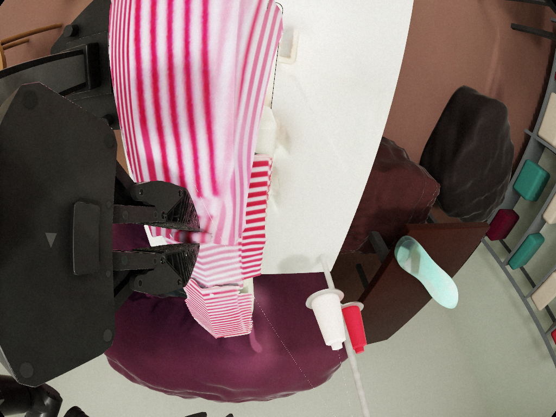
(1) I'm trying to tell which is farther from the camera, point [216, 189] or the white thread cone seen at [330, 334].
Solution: the white thread cone seen at [330, 334]
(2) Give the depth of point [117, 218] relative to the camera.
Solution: roughly 8.6 cm
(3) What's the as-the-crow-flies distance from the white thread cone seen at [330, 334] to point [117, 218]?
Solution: roughly 47.2 cm
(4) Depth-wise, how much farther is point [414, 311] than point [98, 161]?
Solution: roughly 115.4 cm
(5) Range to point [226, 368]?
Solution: roughly 75.9 cm
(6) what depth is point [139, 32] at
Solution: roughly 11.2 cm
